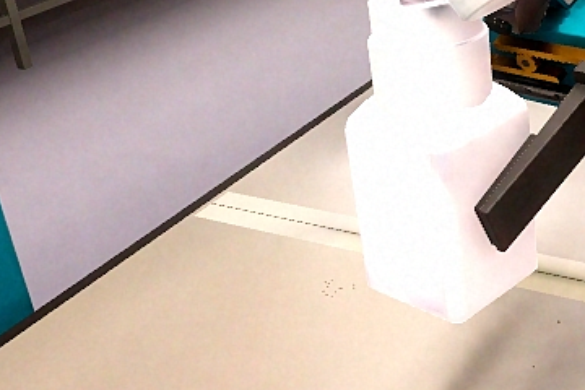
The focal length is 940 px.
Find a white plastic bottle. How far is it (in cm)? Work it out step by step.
Position in the image: (436, 244)
Opposite edges: (436, 113), (461, 322)
Size in pixels = √((461 − 436)² + (322 − 113)²) = 210 px
Physical size ≈ 8.2 cm
Distance from the camera = focal length × physical size / size in pixels = 940 × 8.2 / 210 = 36.7 cm
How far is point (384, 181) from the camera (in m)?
0.357
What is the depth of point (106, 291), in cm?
58.4
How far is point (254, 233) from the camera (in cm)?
63.4
